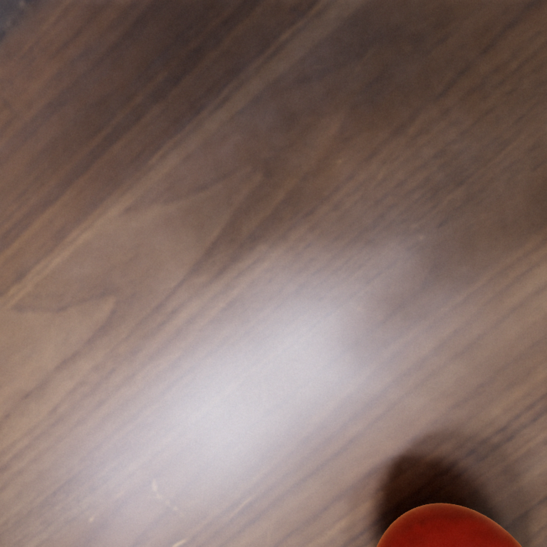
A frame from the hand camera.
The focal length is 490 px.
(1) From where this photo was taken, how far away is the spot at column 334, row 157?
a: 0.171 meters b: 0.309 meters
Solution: a: 0.171 meters
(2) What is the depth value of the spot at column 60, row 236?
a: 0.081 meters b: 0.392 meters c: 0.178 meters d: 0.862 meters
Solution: c: 0.178 meters
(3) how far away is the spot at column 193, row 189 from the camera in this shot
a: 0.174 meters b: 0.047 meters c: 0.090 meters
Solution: a: 0.174 meters
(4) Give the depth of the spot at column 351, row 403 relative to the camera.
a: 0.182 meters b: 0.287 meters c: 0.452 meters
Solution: a: 0.182 meters
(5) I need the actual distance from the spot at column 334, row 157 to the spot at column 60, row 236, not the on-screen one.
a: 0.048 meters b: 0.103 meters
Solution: b: 0.103 meters
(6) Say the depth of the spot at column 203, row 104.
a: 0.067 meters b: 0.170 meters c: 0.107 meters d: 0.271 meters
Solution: b: 0.170 meters
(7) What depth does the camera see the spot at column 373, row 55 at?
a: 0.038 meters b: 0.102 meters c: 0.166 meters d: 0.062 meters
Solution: c: 0.166 meters
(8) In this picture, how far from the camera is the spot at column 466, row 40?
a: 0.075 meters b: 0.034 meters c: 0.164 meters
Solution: c: 0.164 meters
